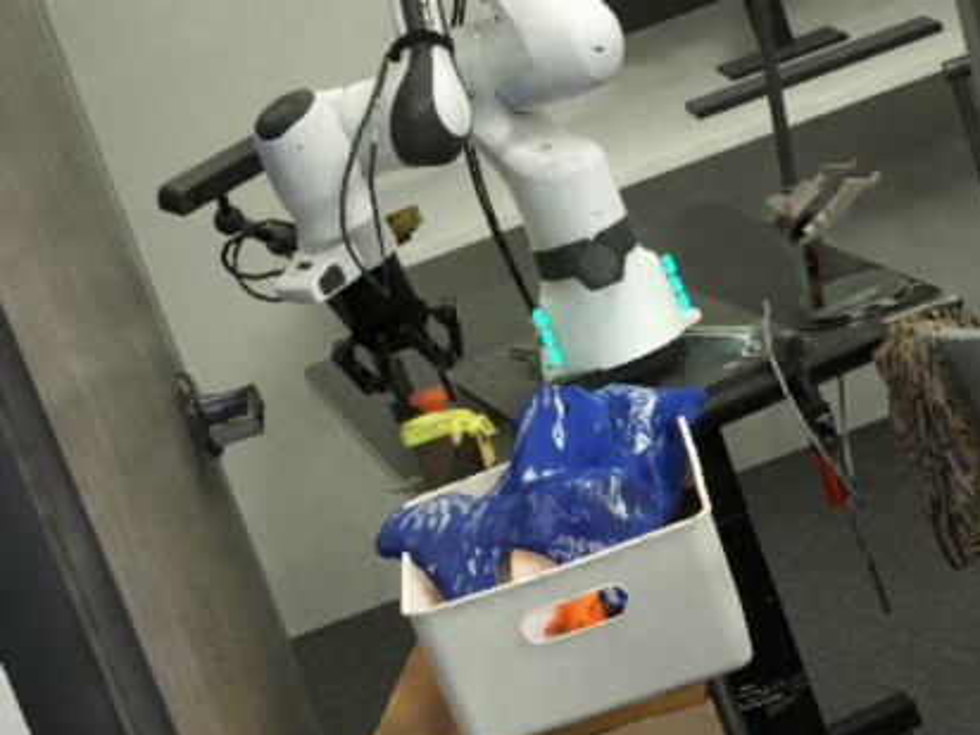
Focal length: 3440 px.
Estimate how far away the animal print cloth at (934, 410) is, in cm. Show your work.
Physical span ≈ 25.3 cm
Edge pixels: (925, 312), (949, 566)
Span in pixels = √((949 − 925)² + (566 − 312)²) = 255 px
Distance = focal length × physical span ÷ span in pixels = 3440 × 25.3 ÷ 255 = 341.3 cm
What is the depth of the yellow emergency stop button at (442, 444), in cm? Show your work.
Physical span ≈ 9.8 cm
Edge pixels: (402, 437), (494, 454)
Span in pixels = √((494 − 402)² + (454 − 437)²) = 94 px
Distance = focal length × physical span ÷ span in pixels = 3440 × 9.8 ÷ 94 = 358.6 cm
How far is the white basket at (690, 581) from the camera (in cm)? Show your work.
Physical span ≈ 28.2 cm
Edge pixels: (419, 640), (719, 540)
Span in pixels = √((719 − 419)² + (640 − 540)²) = 316 px
Distance = focal length × physical span ÷ span in pixels = 3440 × 28.2 ÷ 316 = 307.0 cm
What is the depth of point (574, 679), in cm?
308.9
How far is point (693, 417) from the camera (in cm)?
336.1
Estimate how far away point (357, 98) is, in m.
3.428
